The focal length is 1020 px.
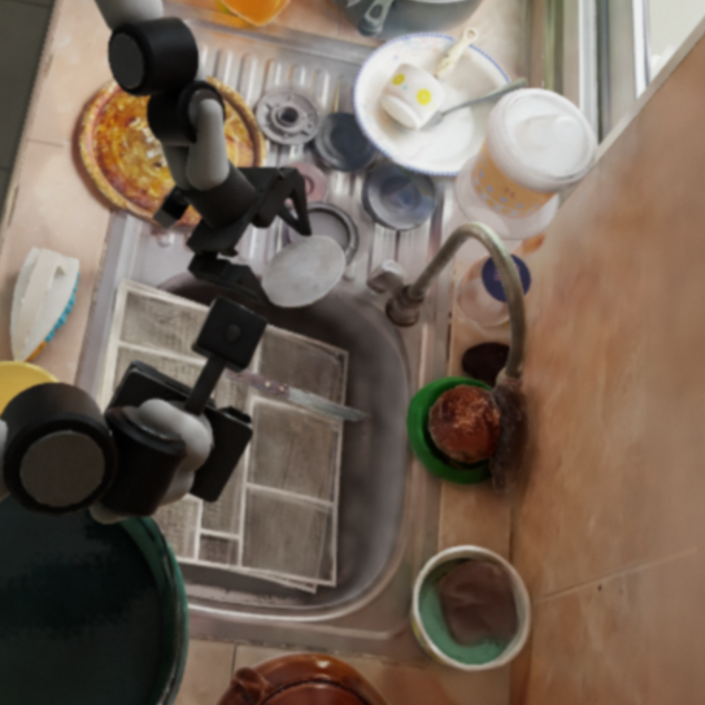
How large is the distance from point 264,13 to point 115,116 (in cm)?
24.7

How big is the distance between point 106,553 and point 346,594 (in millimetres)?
426

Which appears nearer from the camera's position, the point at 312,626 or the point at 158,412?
the point at 158,412

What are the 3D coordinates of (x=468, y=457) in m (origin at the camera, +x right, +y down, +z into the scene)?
(0.134, 0.122, 1.184)

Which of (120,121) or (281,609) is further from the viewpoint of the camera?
(120,121)

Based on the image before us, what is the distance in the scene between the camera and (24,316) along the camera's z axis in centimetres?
109.4

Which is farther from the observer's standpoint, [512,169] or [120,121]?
[120,121]

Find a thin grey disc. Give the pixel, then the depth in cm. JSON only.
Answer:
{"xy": [309, 265], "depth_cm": 104.3}

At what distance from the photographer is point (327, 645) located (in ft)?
3.638

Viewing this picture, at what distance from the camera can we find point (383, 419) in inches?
52.25

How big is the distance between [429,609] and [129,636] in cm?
37.6

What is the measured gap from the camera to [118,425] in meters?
0.622

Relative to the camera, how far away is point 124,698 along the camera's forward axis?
835 mm

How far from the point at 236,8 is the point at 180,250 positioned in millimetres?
345

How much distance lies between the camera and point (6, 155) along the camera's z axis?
221.6 centimetres

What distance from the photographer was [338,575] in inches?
50.18

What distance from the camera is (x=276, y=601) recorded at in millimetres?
1238

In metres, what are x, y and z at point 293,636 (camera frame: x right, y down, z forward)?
(-0.063, 0.305, 1.104)
